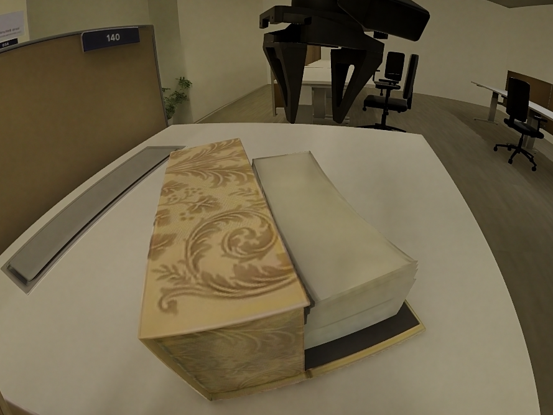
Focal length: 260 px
- Pick the nearer of the grey cable cover near (x=85, y=213) and pixel (x=397, y=19). Use a full sentence.
- Out of the grey cable cover near (x=85, y=213) and pixel (x=397, y=19), closest to the camera is pixel (x=397, y=19).
- Next: the beige patterned tissue box near (x=246, y=330) or pixel (x=412, y=261), which is closer to the camera? Use a full sentence.
- In this photo, of the beige patterned tissue box near (x=246, y=330) and pixel (x=412, y=261), the one closer to the camera is the beige patterned tissue box near (x=246, y=330).
- how far the grey cable cover near (x=85, y=213) from pixel (x=306, y=160)
Round it. Use a full sentence.
- The distance from the grey cable cover near (x=85, y=213) to pixel (x=306, y=160) is 40 cm.
- Pixel (x=176, y=266) vs pixel (x=306, y=160): is the first one farther from the camera?
- No.
